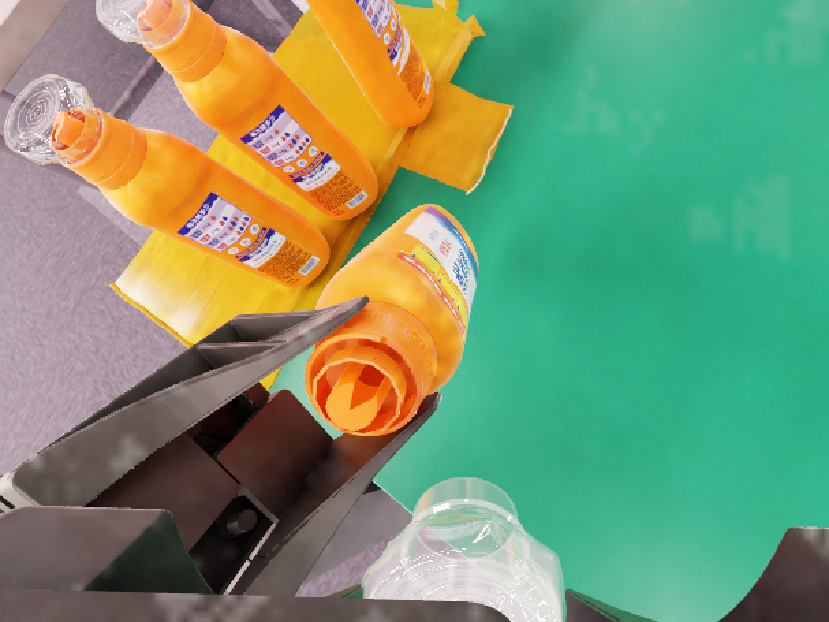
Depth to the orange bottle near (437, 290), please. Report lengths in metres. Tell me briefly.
About 0.229 m from the camera.

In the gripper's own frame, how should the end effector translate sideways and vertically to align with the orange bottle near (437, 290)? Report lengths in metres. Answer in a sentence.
You'd move 0.015 m left and 0.078 m up.

